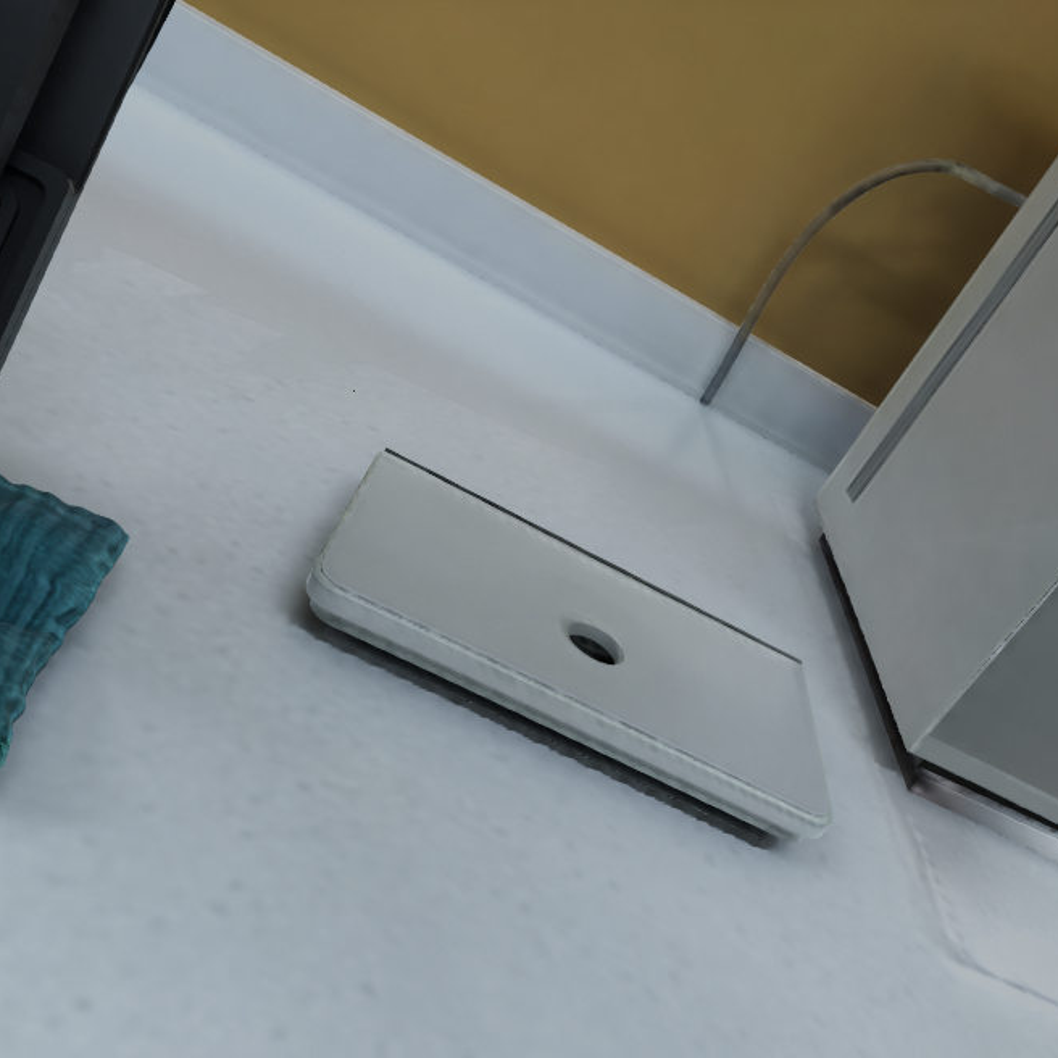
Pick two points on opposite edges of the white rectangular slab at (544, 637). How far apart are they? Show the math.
Real size ≈ 17.8 cm
Edges: (333, 529), (827, 782)
Size in the image = sqrt((827 - 333)^2 + (782 - 529)^2) = 555 px
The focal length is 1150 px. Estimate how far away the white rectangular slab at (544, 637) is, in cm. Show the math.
Distance = focal length * real size / size in the image = 1150 * 17.8 / 555 = 36.9 cm
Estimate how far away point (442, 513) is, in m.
0.394
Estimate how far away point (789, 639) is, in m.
0.528
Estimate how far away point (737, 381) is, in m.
0.757
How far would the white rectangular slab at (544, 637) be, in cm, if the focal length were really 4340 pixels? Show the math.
Distance = focal length * real size / size in the image = 4340 * 17.8 / 555 = 139.2 cm
